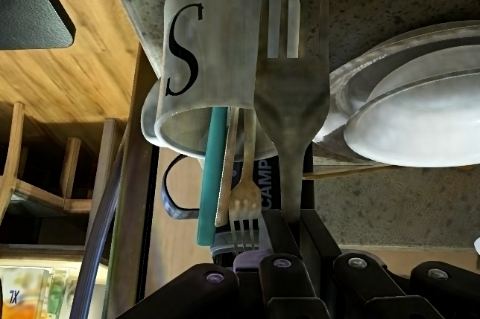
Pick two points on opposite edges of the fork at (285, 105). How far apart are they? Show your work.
Actual size ≈ 2.6 cm
Edges: (253, 105), (330, 105)
Apparent size = 330 - 253 = 77 px
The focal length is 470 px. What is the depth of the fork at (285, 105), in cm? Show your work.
Distance from the camera = focal length × actual size / apparent size = 470 × 2.6 / 77 = 15.9 cm
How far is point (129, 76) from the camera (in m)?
2.083
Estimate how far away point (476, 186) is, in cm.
56.9
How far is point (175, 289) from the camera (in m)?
0.110
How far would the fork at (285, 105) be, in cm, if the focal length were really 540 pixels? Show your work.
Distance from the camera = focal length × actual size / apparent size = 540 × 2.6 / 77 = 18.2 cm
